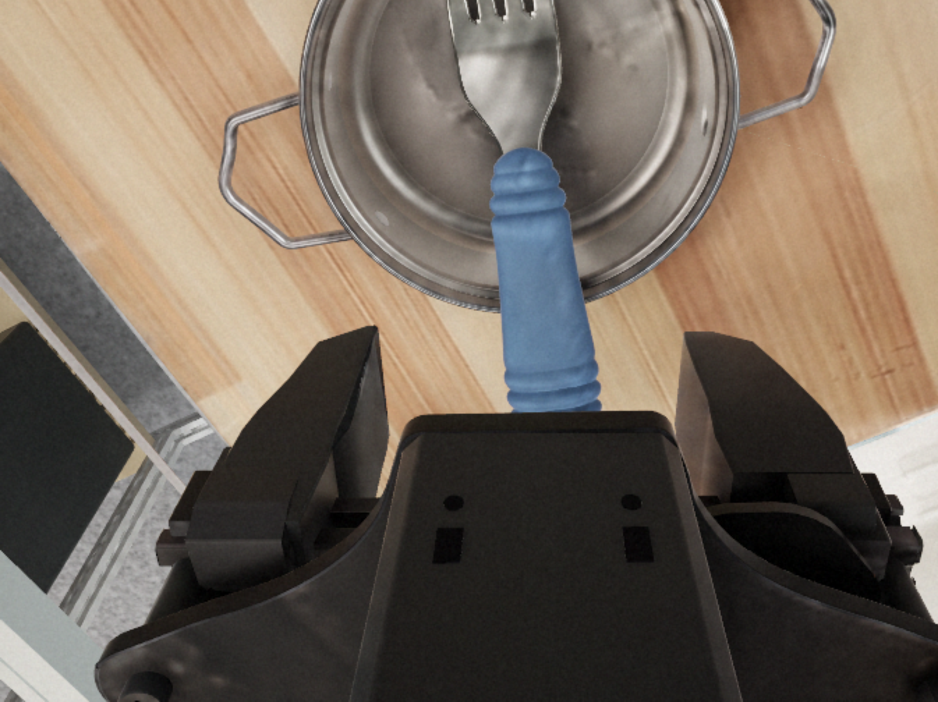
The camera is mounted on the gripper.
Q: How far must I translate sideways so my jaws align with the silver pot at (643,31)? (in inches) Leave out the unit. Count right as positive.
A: 1.1
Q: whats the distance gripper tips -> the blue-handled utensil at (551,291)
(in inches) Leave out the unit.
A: 2.0
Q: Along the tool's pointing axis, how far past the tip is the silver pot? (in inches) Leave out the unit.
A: 3.5
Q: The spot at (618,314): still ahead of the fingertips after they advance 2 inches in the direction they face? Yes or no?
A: Yes.
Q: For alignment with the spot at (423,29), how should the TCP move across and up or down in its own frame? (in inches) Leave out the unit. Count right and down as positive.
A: [-1.0, -1.8]
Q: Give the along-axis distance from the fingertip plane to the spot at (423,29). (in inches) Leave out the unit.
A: 3.5
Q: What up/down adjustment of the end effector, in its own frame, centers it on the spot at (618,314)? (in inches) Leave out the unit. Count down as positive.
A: 1.3
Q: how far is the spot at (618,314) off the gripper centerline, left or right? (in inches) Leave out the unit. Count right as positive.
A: 0.9
